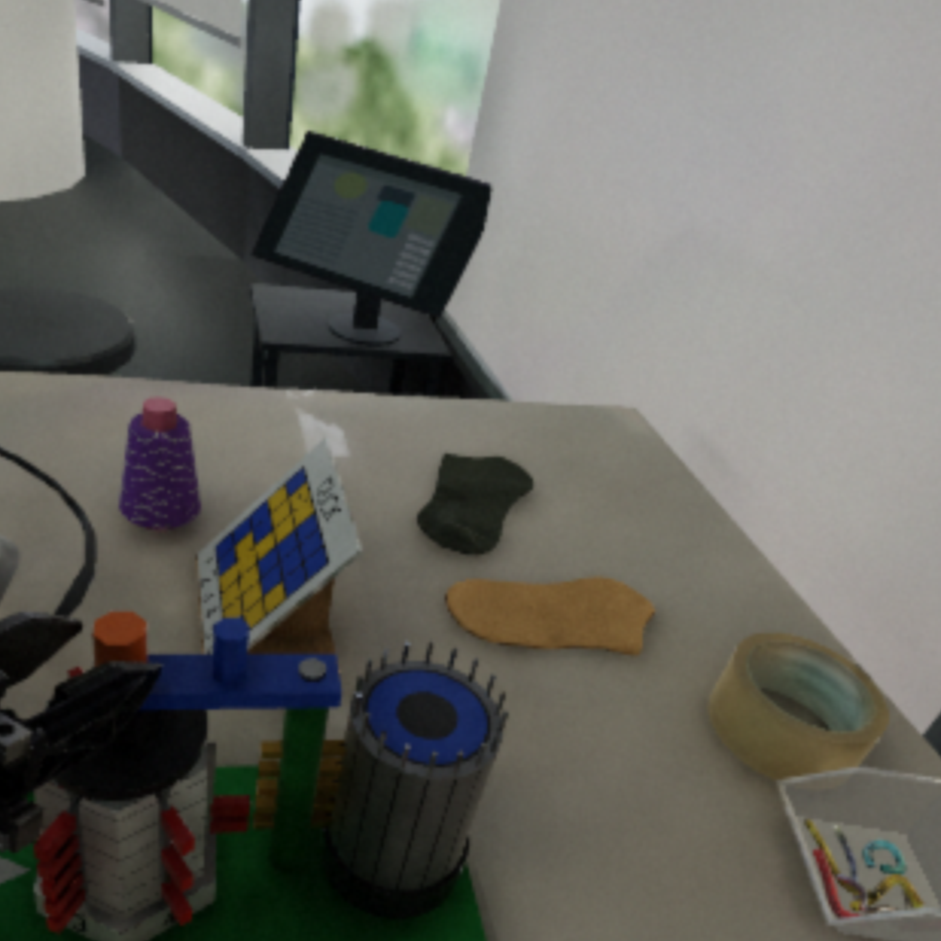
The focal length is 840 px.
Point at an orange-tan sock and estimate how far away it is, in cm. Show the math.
Pixel: (589, 607)
Endpoints: (447, 604), (651, 617)
Size in the image = sqrt((651 - 447)^2 + (617 - 604)^2) = 204 px
Physical size: about 17.1 cm
Distance = focal length * physical size / size in the image = 840 * 17.1 / 204 = 70.4 cm
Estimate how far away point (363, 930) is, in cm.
42.8
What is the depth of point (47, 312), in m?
1.549
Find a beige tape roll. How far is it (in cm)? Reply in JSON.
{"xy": [860, 711], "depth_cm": 59.5}
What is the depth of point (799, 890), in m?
0.508
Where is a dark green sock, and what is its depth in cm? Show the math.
Pixel: (470, 494)
Endpoints: (435, 485), (505, 516)
Size in the image = sqrt((505 - 435)^2 + (516 - 485)^2) = 77 px
Physical size: about 7.2 cm
Distance = focal length * physical size / size in the image = 840 * 7.2 / 77 = 78.5 cm
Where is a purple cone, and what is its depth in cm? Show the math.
Pixel: (162, 458)
Endpoints: (159, 395), (159, 529)
Size in the image = 529 - 395 = 134 px
Physical size: about 10.4 cm
Distance = focal length * physical size / size in the image = 840 * 10.4 / 134 = 65.2 cm
